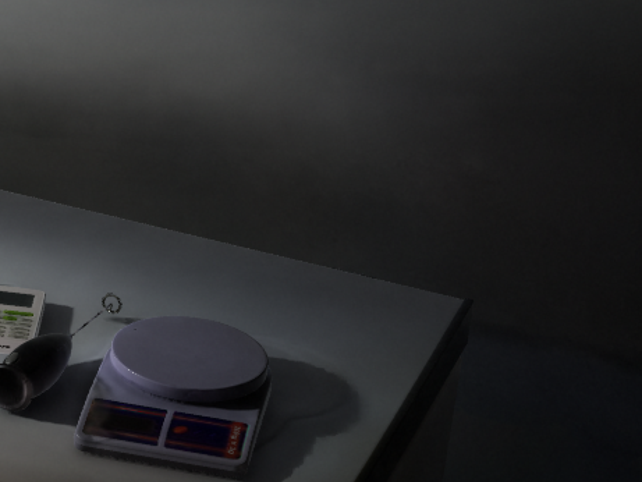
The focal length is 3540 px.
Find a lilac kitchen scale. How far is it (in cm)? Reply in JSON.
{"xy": [170, 404], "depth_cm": 320.7}
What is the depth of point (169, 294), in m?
3.46
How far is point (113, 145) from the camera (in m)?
3.76
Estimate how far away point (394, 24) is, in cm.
359.6
